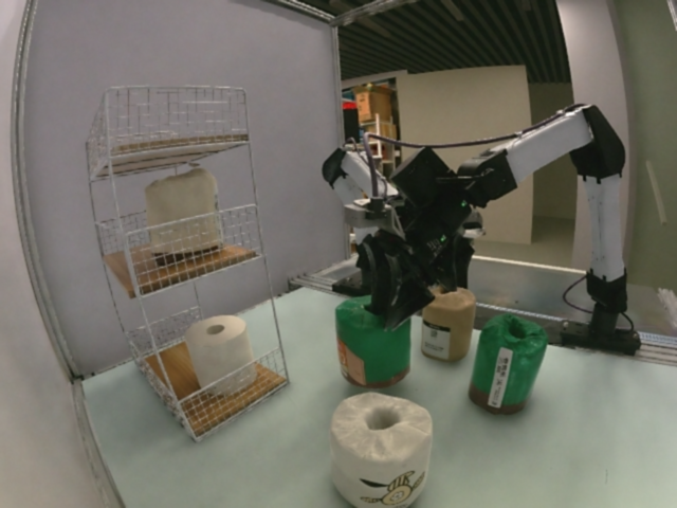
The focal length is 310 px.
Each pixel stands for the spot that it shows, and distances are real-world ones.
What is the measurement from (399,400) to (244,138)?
0.388 m

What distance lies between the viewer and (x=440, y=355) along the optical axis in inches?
21.45

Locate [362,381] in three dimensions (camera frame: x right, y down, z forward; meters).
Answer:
(0.036, 0.192, 0.444)

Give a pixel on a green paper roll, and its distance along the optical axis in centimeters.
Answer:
(370, 345), 41.9 centimeters

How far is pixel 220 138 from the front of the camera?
37.3cm

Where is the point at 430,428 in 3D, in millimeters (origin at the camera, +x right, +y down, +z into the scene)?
(92, 174, 271)

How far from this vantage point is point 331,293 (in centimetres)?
92.9

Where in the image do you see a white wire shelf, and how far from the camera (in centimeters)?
[106,107], 24.7 centimeters

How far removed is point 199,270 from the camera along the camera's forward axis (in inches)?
14.79

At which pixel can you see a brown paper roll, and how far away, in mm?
(445, 318), 524 mm

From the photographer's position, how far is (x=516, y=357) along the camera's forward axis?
14.08 inches

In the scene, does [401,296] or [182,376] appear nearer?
[401,296]

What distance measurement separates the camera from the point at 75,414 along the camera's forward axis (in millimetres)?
397

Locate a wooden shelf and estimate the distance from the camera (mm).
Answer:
[146,143], 297 mm

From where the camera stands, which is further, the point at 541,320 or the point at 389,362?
the point at 541,320

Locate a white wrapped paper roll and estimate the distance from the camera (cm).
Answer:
(395, 475), 23.8 cm

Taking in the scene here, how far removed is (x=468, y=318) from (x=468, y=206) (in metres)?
0.220

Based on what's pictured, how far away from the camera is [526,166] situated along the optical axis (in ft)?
1.254

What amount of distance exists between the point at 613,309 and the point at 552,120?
1.252 ft

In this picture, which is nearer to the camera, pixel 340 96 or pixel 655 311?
pixel 655 311

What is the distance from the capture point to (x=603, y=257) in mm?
429

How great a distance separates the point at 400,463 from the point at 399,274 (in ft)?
0.707
